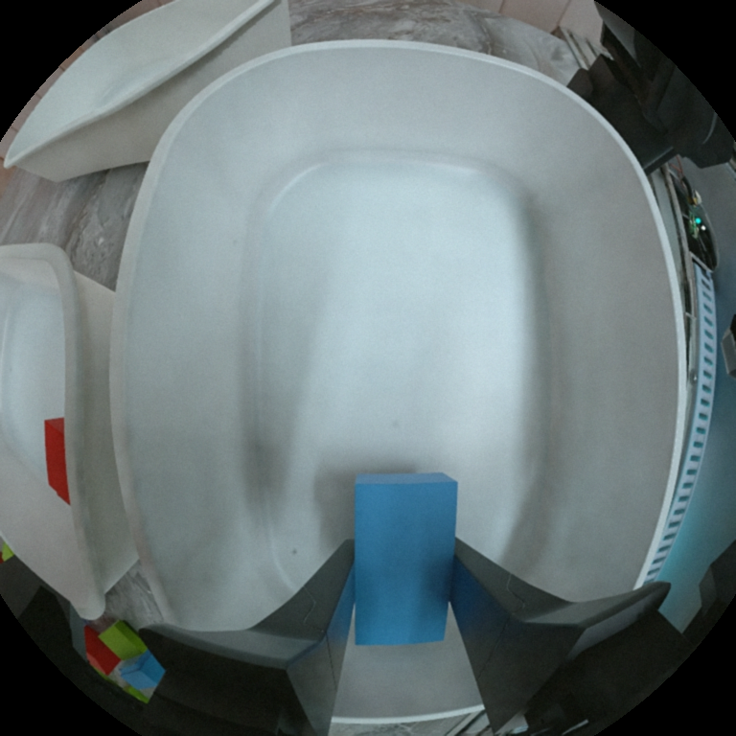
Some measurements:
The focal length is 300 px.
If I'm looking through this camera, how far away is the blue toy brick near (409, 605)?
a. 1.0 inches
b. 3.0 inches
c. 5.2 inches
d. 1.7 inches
b

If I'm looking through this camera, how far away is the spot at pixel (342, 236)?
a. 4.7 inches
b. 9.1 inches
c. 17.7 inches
a

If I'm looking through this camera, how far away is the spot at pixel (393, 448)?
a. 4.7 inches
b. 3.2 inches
a

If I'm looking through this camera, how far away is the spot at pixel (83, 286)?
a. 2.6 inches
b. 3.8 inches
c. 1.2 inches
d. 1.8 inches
a

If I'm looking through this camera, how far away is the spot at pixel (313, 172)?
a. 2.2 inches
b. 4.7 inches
b

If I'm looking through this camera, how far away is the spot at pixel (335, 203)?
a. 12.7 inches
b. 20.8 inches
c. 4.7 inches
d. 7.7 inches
c

